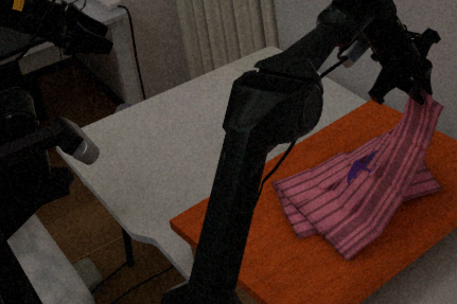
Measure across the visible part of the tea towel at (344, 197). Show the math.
Real span ~ 27.1 cm
Edge pixels: (293, 231), (429, 144)
Span in the image = sqrt((429 - 293)**2 + (231 - 144)**2) = 161 px
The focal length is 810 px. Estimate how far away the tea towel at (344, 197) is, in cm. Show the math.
Depth = focal length * real span / span in the image = 810 * 27.1 / 161 = 136.3 cm
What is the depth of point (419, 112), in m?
1.313
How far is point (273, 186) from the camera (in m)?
1.467
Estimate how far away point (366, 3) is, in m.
1.106
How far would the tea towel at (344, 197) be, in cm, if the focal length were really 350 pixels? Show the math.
Depth = focal length * real span / span in the image = 350 * 27.1 / 161 = 58.9 cm
